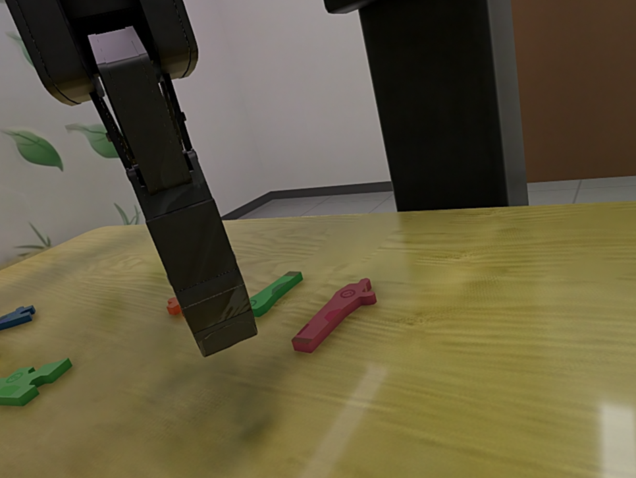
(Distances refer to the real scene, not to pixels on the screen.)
line length the spot at pixel (170, 235) to the spot at pixel (160, 153) = 3 cm
lens-to-spot at pixel (157, 42) distance = 15 cm
the spot at pixel (160, 153) distance from viewpoint = 14 cm
depth to the spot at pixel (430, 51) = 49 cm
farther from lens, the spot at pixel (170, 235) or the spot at pixel (389, 157) = The spot at pixel (389, 157)
measured depth of the spot at pixel (108, 68) = 13 cm
